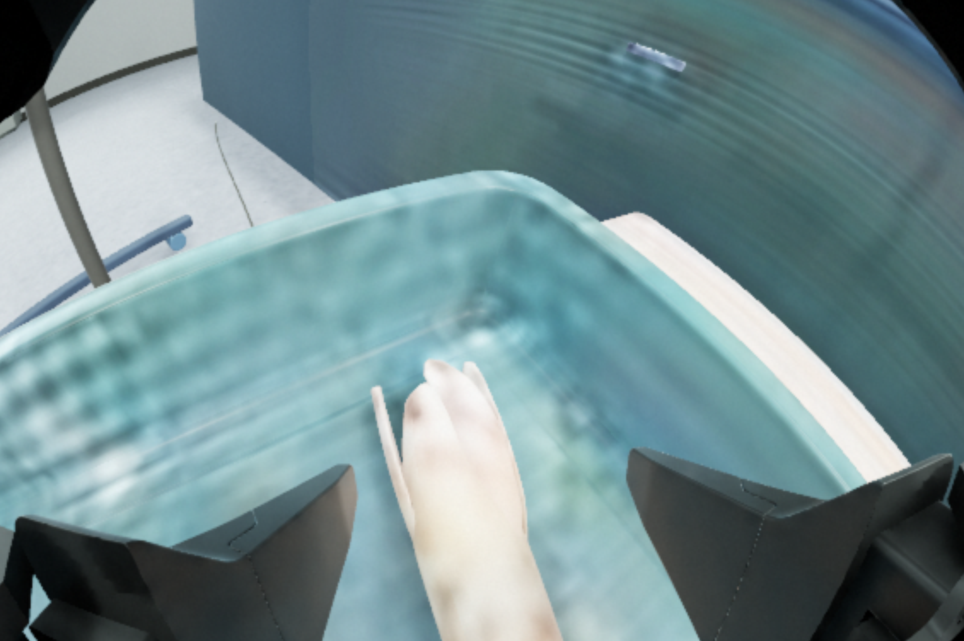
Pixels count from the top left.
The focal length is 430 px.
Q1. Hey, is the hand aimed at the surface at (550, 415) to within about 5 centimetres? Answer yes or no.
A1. yes

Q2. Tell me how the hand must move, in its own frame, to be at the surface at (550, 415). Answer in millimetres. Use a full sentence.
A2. It's 31 millimetres to the right, 10 millimetres down and 71 millimetres forward in the gripper's frame.

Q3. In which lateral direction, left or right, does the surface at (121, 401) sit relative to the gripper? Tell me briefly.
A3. Measured against the claw, the surface at (121, 401) lies left.

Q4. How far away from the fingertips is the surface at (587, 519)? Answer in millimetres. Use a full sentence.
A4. Measured at the fingertips, my distance to the surface at (587, 519) is 63 millimetres.

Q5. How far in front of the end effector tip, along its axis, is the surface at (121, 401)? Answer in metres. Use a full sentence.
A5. Along where the gripper points, the separation between its tips and the surface at (121, 401) is 0.022 metres.

